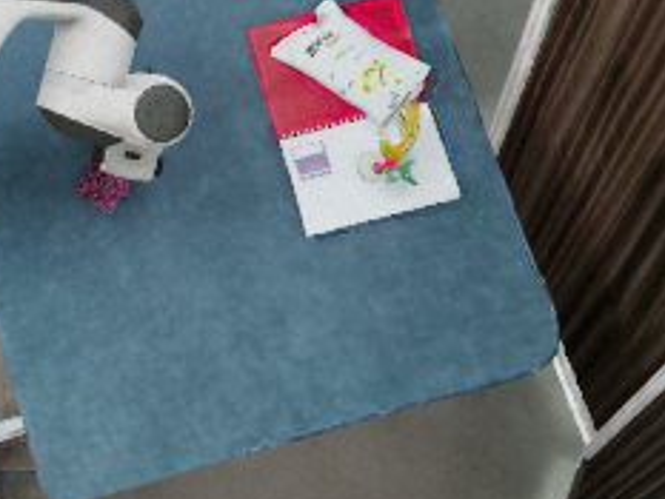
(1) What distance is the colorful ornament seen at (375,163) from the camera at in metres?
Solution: around 2.78 m
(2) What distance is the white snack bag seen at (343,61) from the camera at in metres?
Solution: around 2.81 m
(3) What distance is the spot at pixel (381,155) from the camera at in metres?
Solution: around 2.79 m
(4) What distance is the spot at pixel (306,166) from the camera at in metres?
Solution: around 2.79 m
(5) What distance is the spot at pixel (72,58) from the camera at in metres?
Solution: around 2.34 m
